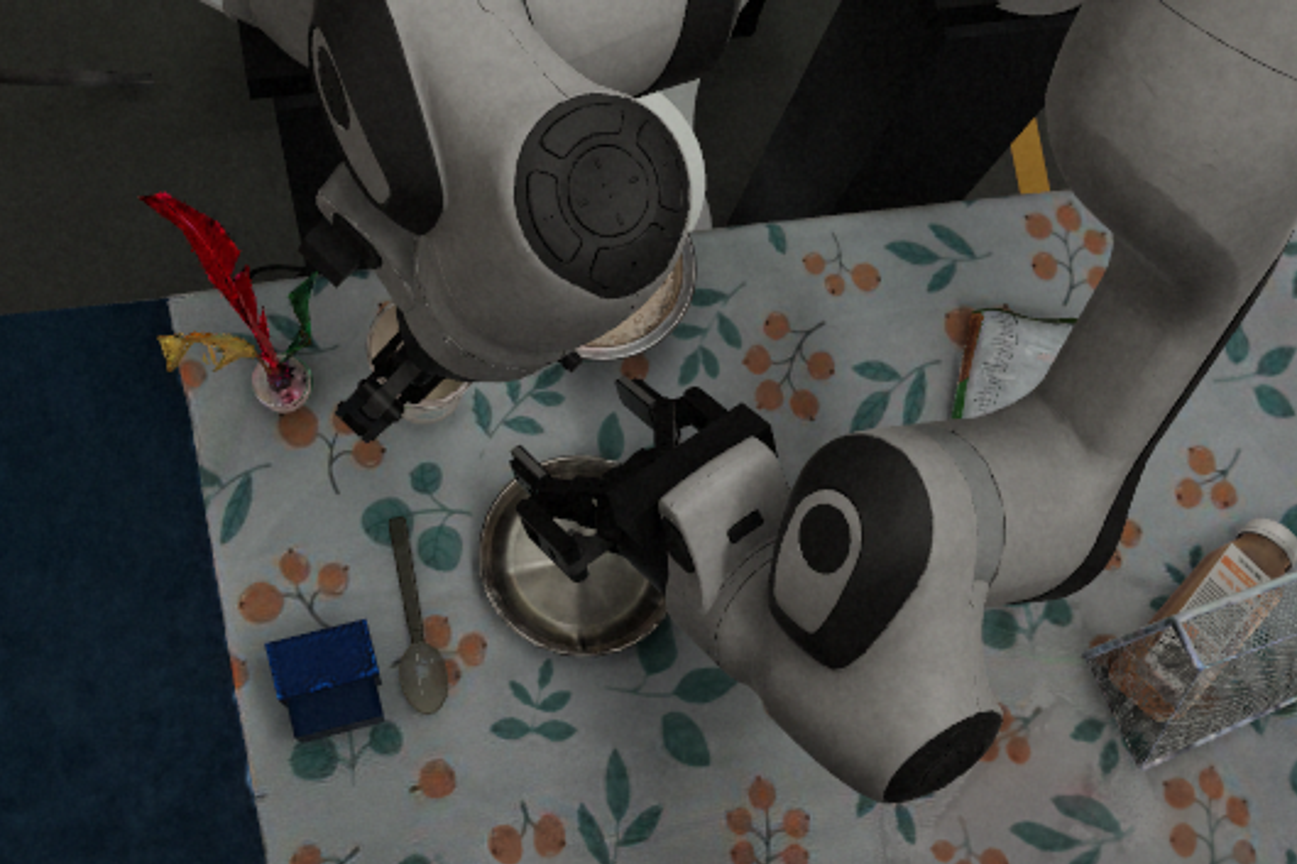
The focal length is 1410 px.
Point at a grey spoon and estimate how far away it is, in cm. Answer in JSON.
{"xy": [424, 698], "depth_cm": 92.1}
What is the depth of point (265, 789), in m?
0.903
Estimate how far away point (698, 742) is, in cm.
94.3
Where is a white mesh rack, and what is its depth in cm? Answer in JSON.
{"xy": [1281, 581], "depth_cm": 88.1}
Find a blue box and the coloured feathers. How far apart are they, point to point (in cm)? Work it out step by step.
Blue box: pixel (329, 659), depth ≈ 86.1 cm
Coloured feathers: pixel (282, 385), depth ≈ 92.2 cm
Difference across the image ≈ 18.1 cm
Depth difference = 92.2 - 86.1 = 6.1 cm
Straight-line distance = sqrt(difference across the image^2 + depth difference^2) = sqrt(18.1^2 + 6.1^2) = 19.1 cm
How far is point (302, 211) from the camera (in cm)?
115.0
